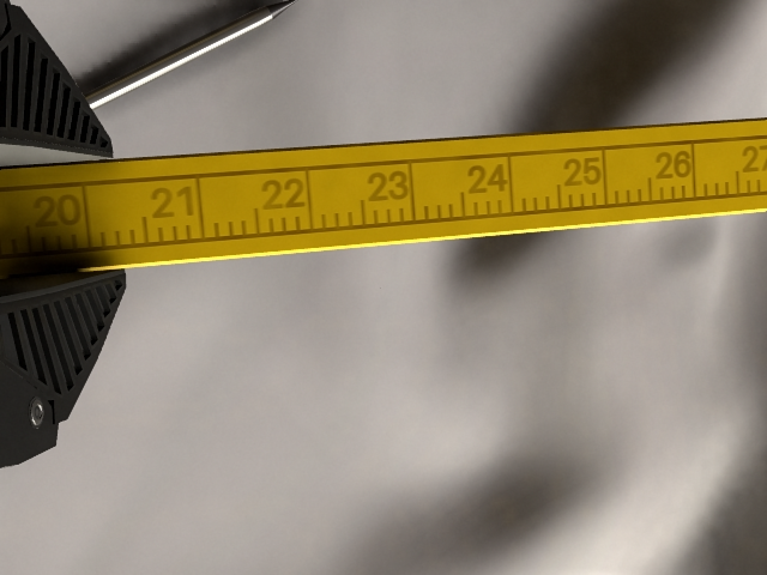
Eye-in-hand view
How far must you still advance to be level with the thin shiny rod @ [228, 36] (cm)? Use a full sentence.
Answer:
Measured along the approach axis, the fingertips are short of the thin shiny rod @ [228, 36] by 17.0cm.
